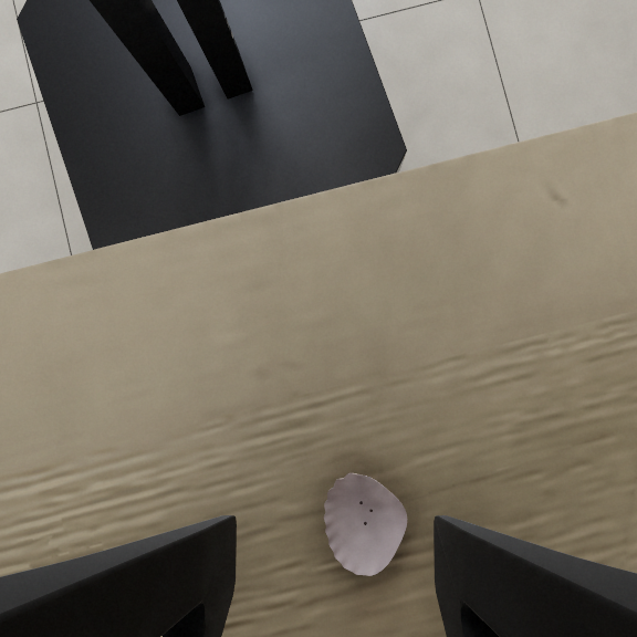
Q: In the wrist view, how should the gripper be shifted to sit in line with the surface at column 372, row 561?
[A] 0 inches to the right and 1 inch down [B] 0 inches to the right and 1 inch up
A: A
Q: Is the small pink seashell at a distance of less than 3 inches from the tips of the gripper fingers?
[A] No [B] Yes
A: B
